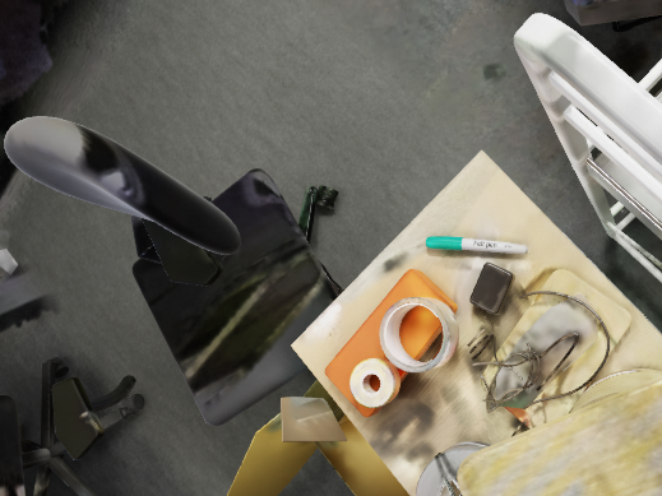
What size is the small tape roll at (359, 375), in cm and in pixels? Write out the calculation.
Real size ≈ 6.9 cm
Edge pixels: (349, 383), (400, 383)
Apparent size = 400 − 349 = 51 px
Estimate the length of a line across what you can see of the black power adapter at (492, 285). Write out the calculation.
Real size ≈ 5.9 cm
Edge pixels: (483, 309), (501, 267)
Apparent size = √((501 − 483)² + (309 − 267)²) = 46 px
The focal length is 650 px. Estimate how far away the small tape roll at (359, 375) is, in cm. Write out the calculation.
Distance from the camera = focal length × real size / apparent size = 650 × 6.9 / 51 = 87.9 cm
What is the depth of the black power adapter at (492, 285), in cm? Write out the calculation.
Distance from the camera = focal length × real size / apparent size = 650 × 5.9 / 46 = 83.4 cm
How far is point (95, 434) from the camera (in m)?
1.441
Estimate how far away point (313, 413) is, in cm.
140.4
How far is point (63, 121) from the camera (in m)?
1.030
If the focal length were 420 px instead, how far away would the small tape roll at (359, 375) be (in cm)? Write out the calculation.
Distance from the camera = focal length × real size / apparent size = 420 × 6.9 / 51 = 56.8 cm
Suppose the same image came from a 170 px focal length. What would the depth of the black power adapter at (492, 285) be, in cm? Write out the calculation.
Distance from the camera = focal length × real size / apparent size = 170 × 5.9 / 46 = 21.8 cm
